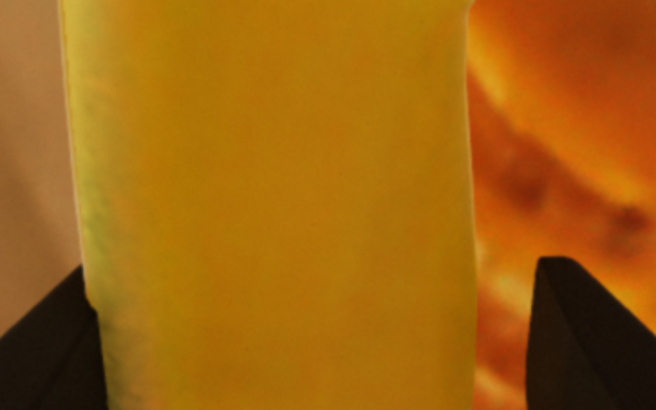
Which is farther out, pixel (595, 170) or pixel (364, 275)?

It's pixel (595, 170).

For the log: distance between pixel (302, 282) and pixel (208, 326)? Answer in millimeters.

It's about 8 mm.

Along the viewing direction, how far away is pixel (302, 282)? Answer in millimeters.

That's 100 mm.

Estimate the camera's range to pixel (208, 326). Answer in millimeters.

It's roughly 101 mm from the lens.

